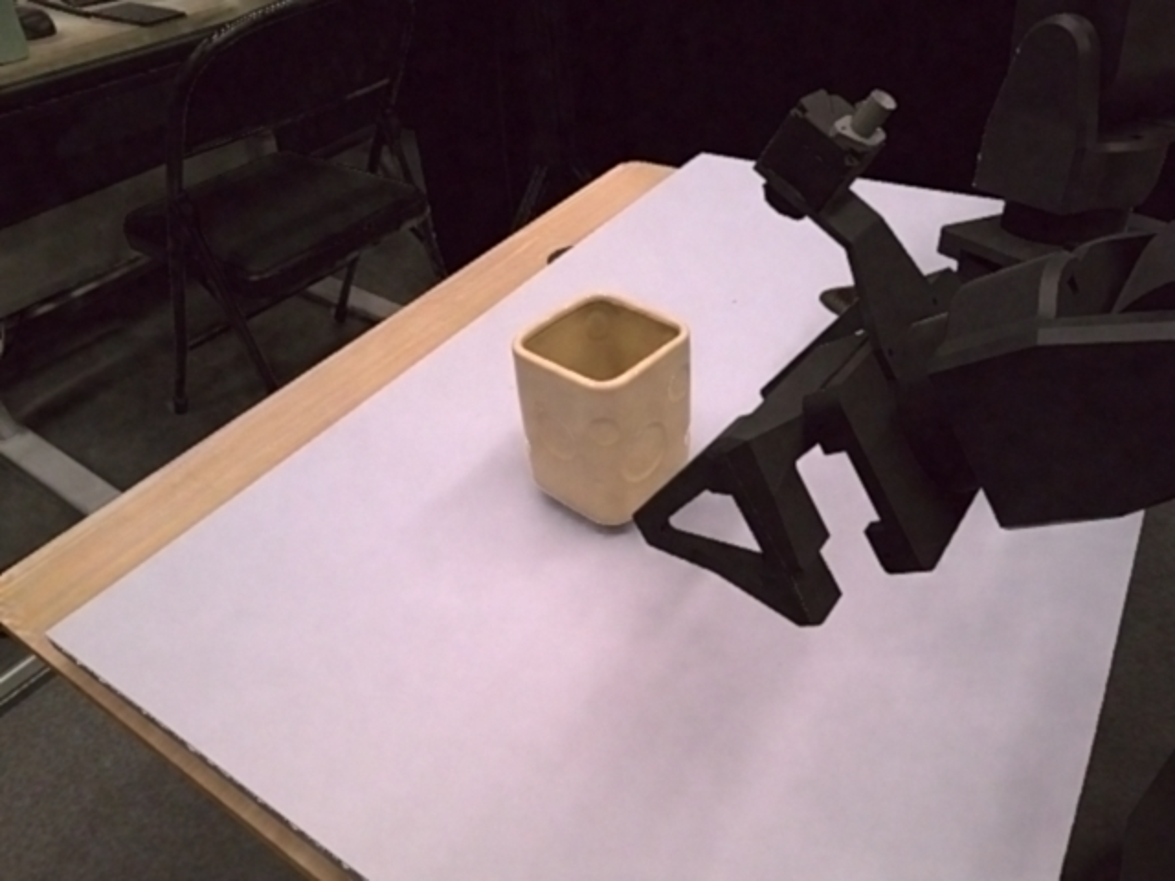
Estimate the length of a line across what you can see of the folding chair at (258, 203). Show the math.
Physical size: about 50.9 cm
Edge pixels: (125, 220), (414, 184)
Size in the image = sqrt((414 - 125)^2 + (220 - 184)^2) = 291 px
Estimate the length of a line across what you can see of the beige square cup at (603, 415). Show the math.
Physical size: about 14.1 cm
Edge pixels: (599, 292), (607, 524)
Size in the image = sqrt((607 - 599)^2 + (524 - 292)^2) = 232 px
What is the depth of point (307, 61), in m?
1.25
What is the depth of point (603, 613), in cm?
46.6
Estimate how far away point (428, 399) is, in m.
0.63
